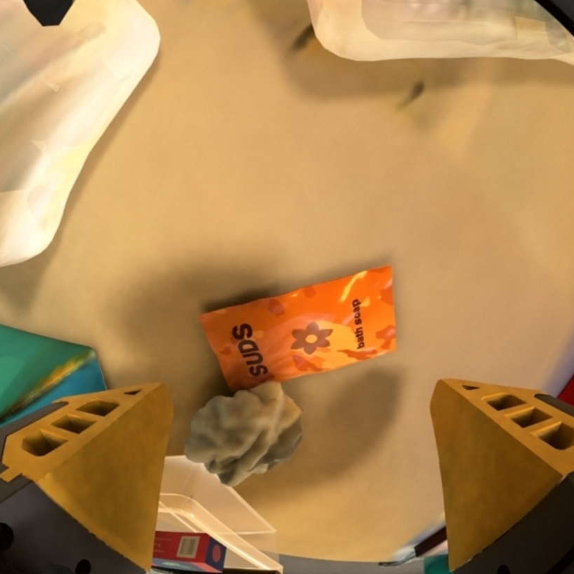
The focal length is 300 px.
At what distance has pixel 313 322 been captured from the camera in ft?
0.382

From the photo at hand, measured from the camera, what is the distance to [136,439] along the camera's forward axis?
6.7 centimetres

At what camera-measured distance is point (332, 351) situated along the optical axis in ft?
0.399

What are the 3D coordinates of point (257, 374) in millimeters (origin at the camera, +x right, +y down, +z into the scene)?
(-13, 40, 129)

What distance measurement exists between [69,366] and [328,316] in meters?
0.134

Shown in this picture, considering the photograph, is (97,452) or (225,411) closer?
(97,452)

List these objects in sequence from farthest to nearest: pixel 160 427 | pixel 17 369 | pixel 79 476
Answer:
pixel 17 369 → pixel 160 427 → pixel 79 476

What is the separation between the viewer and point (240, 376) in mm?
132

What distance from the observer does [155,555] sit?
4.54 inches

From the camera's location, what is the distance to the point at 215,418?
124mm

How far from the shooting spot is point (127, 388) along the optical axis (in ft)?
0.265

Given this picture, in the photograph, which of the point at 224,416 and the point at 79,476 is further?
the point at 224,416

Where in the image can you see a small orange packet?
(267, 349)

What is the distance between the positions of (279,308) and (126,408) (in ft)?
0.225

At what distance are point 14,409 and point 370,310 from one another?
0.174 m

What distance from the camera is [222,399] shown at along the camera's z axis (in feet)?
0.402

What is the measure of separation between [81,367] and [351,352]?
0.137 metres

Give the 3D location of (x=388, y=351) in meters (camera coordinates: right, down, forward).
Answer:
(0.046, 0.029, 0.126)
